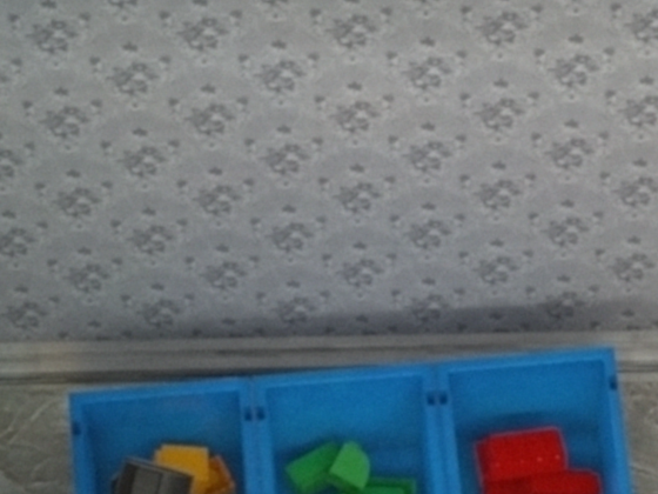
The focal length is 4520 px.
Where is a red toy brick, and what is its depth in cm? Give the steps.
Position in the image: (539, 456)
Opposite edges: (485, 459), (563, 448)
Apparent span = √((563 − 485)² + (459 − 448)²) = 79 px
Real span ≈ 6.7 cm
Distance from the camera = focal length × real span / apparent span = 4520 × 6.7 / 79 = 383.3 cm
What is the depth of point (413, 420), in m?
3.83
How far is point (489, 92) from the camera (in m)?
3.57
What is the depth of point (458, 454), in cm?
386.0
